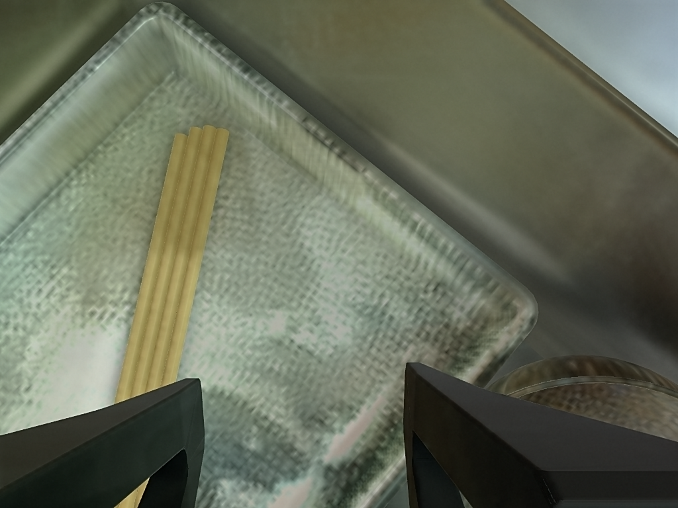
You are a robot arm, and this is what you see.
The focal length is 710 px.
The vector from the wooden chopsticks seen at [183, 309] to the point at [240, 286] has a length of 3 cm.
The distance from the camera to the point at [68, 395] comes out to 32 cm.
Of the point at [449, 383] and the point at [321, 130], the one in front from the camera's view is the point at [449, 383].
Judging by eye, the wooden chopsticks seen at [183, 309] are 32 cm from the camera.
The actual distance between the point at [321, 130] and the point at [213, 499] is close to 16 cm.
The point at [240, 286] appears at a camera distance of 32 cm.
Along the camera's viewing axis, the point at [373, 452] is 30 cm out.
